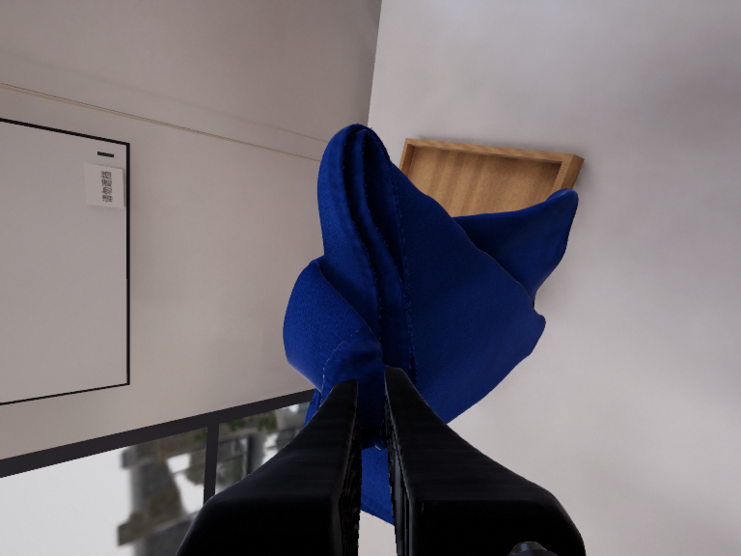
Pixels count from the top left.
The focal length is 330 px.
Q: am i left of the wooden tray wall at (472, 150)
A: Yes
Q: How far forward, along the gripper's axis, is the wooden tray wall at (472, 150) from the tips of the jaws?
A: Around 343 millimetres
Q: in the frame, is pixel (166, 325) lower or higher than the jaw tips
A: Higher
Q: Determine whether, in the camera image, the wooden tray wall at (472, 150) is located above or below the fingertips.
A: Above
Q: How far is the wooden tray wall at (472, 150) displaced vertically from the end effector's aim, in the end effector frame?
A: 117 millimetres up
